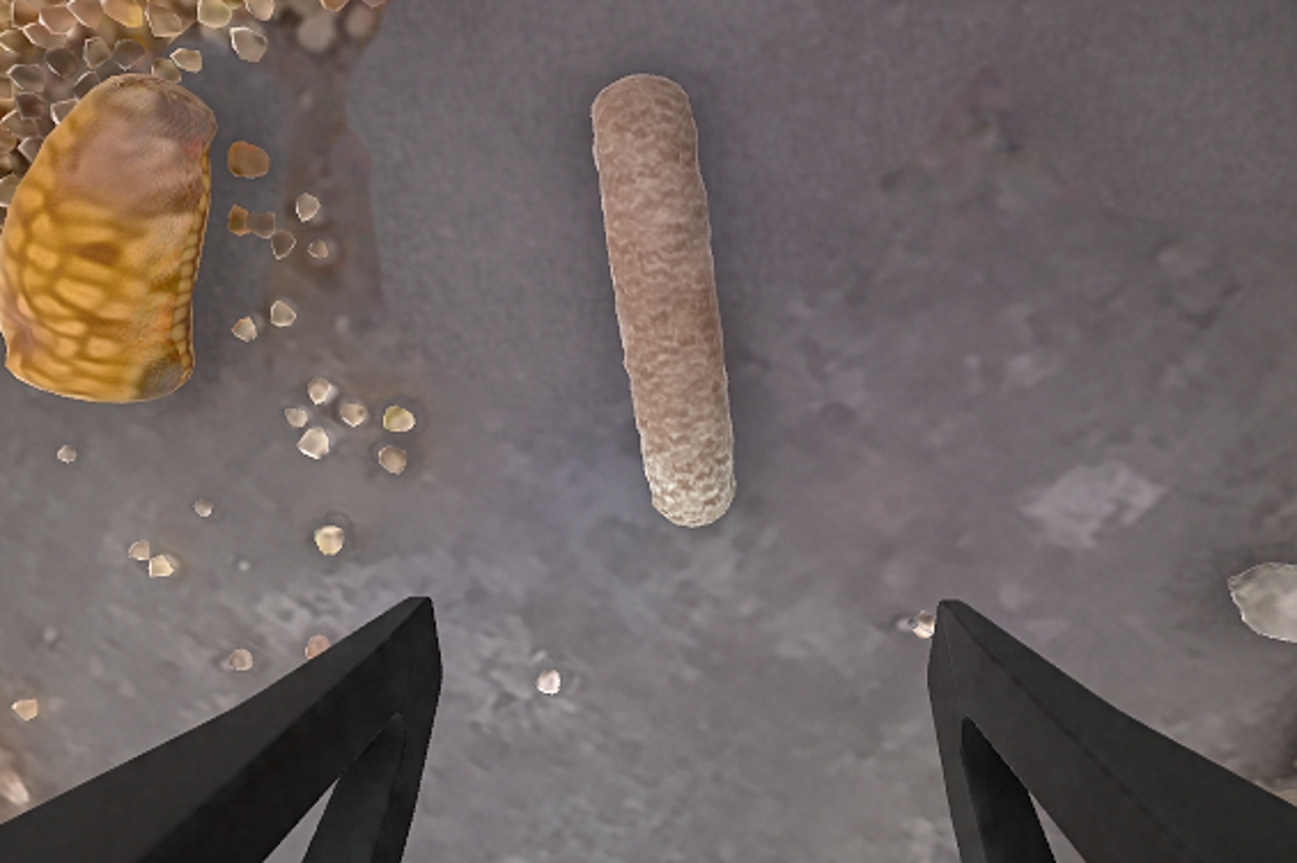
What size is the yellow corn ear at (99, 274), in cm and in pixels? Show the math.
True size ≈ 7.7 cm
Edge pixels: (87, 401), (119, 76)
Apparent size = √((119 - 87)² + (401 - 76)²) = 327 px
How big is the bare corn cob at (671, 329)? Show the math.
True size ≈ 10.9 cm
Edge pixels: (635, 76), (700, 525)
Apparent size = √((700 - 635)² + (525 - 76)²) = 454 px
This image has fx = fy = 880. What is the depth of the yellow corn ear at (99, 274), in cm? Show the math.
Distance = focal length · true size / apparent size = 880 · 7.7 / 327 = 20.7 cm
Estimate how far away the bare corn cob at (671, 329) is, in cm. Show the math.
Distance = focal length · true size / apparent size = 880 · 10.9 / 454 = 21.1 cm
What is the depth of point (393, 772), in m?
0.101
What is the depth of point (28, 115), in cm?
21.6
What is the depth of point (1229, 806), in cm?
6.5
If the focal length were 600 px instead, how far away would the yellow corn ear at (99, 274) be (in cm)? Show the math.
Distance = focal length · true size / apparent size = 600 · 7.7 / 327 = 14.1 cm
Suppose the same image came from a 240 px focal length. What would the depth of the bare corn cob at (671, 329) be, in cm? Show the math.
Distance = focal length · true size / apparent size = 240 · 10.9 / 454 = 5.8 cm
